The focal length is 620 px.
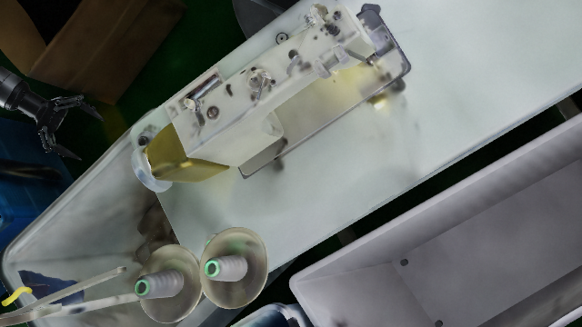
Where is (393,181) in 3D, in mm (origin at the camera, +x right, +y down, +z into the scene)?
(227, 39, 1367)

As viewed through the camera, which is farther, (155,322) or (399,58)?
(155,322)

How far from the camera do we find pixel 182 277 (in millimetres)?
1212

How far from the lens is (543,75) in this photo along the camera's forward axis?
125.3 centimetres

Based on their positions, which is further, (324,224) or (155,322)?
(155,322)

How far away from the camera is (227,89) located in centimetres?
129.8

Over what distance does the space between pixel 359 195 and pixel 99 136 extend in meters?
1.610

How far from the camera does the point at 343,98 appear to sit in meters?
1.427

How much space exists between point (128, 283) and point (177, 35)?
39.82 inches

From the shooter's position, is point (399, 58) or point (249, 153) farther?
point (249, 153)

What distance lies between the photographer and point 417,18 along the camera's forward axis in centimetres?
136.7

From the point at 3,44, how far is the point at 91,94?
386mm

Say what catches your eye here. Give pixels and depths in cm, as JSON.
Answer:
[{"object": "cream sewing machine", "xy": [319, 85], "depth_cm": 145.3}, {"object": "thread cone", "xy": [167, 282], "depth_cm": 116.4}, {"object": "thread stand", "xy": [243, 240], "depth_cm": 117.8}, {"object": "large carton", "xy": [61, 69], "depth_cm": 225.6}]

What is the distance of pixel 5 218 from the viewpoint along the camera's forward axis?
217.9cm

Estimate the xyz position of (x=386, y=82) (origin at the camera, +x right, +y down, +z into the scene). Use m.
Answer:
(0.216, -0.183, 1.387)

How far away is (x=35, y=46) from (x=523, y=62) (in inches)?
68.09

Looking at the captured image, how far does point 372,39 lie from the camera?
4.615ft

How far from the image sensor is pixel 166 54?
2.538m
